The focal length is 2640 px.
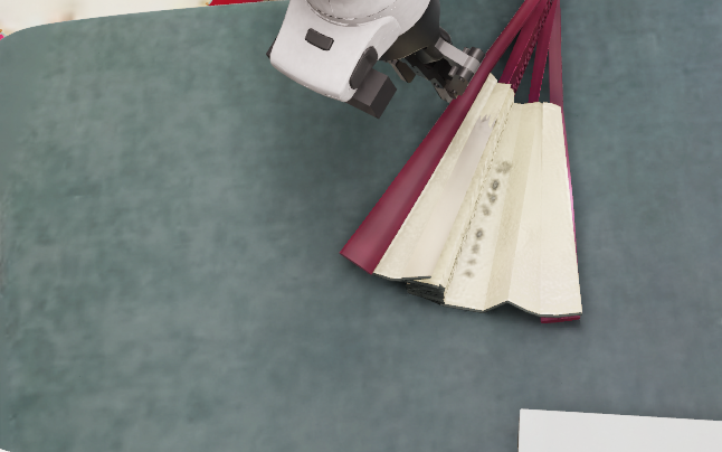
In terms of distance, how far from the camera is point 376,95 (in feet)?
6.011

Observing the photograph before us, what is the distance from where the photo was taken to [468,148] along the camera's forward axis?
208.6cm

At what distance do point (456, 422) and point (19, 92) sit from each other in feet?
1.496

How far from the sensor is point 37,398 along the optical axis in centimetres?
202.3

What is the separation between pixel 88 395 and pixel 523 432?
337mm

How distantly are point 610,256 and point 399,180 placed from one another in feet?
0.579

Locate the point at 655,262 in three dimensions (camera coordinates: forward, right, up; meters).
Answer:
(2.065, 0.231, -0.028)

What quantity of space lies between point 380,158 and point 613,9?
0.236 metres

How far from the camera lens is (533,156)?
2095 millimetres

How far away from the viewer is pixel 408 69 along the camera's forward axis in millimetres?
2009

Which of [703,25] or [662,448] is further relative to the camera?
[703,25]

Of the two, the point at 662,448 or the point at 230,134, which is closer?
the point at 662,448

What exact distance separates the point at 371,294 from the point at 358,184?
0.098m

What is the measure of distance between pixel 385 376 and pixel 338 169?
0.603 feet

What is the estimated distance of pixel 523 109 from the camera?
2.124m

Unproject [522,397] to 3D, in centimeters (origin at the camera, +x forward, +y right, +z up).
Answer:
(201.6, 12.3, -13.1)

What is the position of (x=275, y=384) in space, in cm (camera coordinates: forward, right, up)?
(202.5, -6.6, -12.1)

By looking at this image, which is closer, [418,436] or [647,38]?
[418,436]

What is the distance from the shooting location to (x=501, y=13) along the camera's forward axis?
2.169 metres

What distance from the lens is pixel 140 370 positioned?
2032 mm

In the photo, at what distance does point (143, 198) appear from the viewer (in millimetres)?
2099
